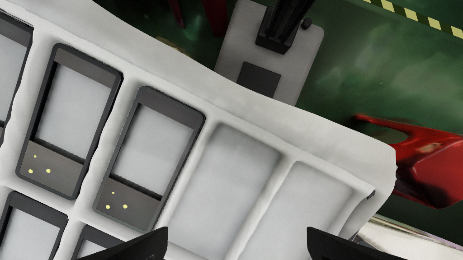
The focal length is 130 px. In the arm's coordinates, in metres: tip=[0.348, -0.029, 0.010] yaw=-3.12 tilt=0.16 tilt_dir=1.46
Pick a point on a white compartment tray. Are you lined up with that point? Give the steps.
White compartment tray: pixel (24, 110)
Where the gripper would land: (235, 180)
Offset right in the picture ~ -0.228 m
Offset up in the picture ~ 0.083 m
Picture right, in the arm's axes = (cos(yaw), sin(yaw)) = (cos(-3.12), sin(-3.12)) = (-1.000, -0.022)
Picture up, in the arm's axes = (-sin(yaw), cos(yaw)) = (0.022, -1.000)
Move = offset right * picture right + offset up * picture up = -0.228 * (-1.000, -0.022) + 0.083 * (0.022, -1.000) = (0.230, -0.078) m
Goal = tip + move = (0.348, -0.029) + (0.230, -0.078) = (0.578, -0.107) m
Length of the move = sqrt(0.230**2 + (-0.078)**2) = 0.243 m
Lined up (within 0.02 m)? 0.243 >= 0.02, so no
